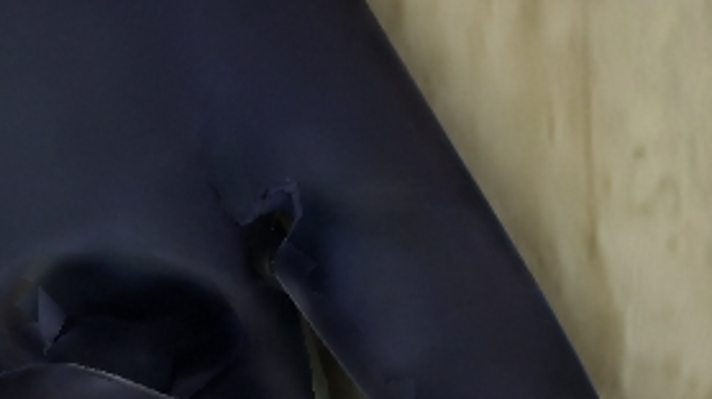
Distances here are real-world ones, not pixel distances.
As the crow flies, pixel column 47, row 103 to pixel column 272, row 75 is 2.1 cm.
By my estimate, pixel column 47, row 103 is 51.2 cm from the camera.
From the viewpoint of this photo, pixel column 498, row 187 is 52.9 cm away.
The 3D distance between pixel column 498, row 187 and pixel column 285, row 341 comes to 3.2 cm.
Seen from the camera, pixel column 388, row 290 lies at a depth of 49.8 cm.
